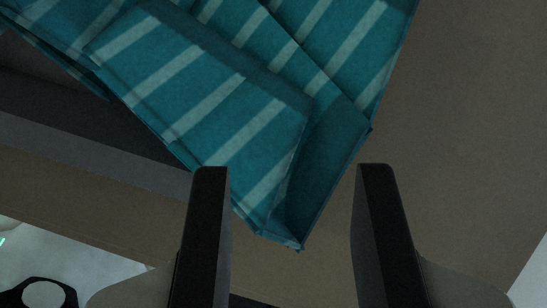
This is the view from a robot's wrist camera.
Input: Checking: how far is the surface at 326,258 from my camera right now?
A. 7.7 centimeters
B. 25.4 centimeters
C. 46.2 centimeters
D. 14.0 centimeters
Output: C. 46.2 centimeters
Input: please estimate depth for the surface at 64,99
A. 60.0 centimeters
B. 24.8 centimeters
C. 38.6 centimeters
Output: C. 38.6 centimeters
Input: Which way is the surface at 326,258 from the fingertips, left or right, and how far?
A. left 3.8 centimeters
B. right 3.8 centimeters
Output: B. right 3.8 centimeters
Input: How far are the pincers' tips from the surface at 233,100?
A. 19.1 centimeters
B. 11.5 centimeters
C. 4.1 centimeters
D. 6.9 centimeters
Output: A. 19.1 centimeters
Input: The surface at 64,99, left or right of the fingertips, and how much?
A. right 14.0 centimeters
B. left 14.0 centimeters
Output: B. left 14.0 centimeters
